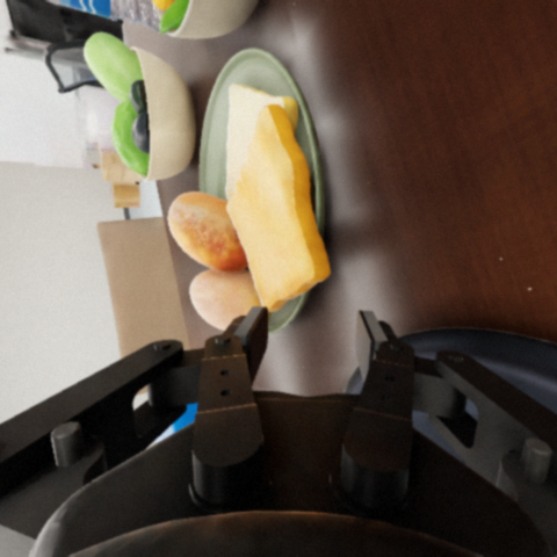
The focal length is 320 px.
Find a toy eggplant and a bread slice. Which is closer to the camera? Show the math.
Toy eggplant: pixel (142, 128), depth ~ 38.7 cm
Bread slice: pixel (266, 222), depth ~ 24.8 cm
Depths: 24.8 < 38.7
Answer: bread slice
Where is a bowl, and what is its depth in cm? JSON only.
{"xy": [166, 91], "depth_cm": 39.5}
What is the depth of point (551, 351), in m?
0.12
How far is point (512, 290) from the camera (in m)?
0.14
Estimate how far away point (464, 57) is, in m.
0.14
